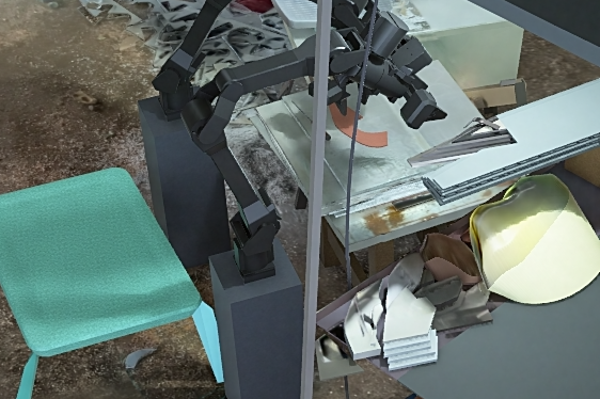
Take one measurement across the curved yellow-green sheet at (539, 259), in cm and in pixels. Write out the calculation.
Physical size ~ 20.8 cm
Edges: (502, 198), (563, 298)
Size in pixels = sqrt((563 - 502)**2 + (298 - 198)**2) = 117 px
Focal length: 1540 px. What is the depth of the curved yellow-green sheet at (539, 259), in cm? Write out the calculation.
Depth = focal length * physical size / size in pixels = 1540 * 20.8 / 117 = 273.8 cm
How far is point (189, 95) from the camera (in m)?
3.251
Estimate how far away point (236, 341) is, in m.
2.901
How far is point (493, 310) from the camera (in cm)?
255.8
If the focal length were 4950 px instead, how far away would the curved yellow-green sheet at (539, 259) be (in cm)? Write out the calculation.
Depth = focal length * physical size / size in pixels = 4950 * 20.8 / 117 = 880.0 cm
